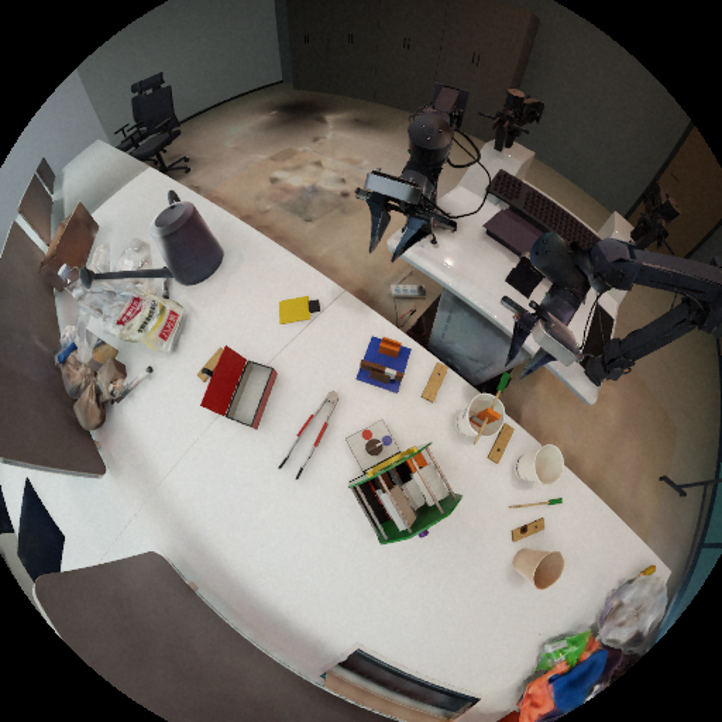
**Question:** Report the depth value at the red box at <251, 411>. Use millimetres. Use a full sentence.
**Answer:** From the viewpoint of this photo, the red box at <251, 411> is 506 mm away.

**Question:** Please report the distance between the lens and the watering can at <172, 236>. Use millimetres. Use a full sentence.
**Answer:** The depth of the watering can at <172, 236> is 479 mm.

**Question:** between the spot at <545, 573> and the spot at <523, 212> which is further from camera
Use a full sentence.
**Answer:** In this photo, of the spot at <545, 573> and the spot at <523, 212>, the more distant one is the spot at <523, 212>.

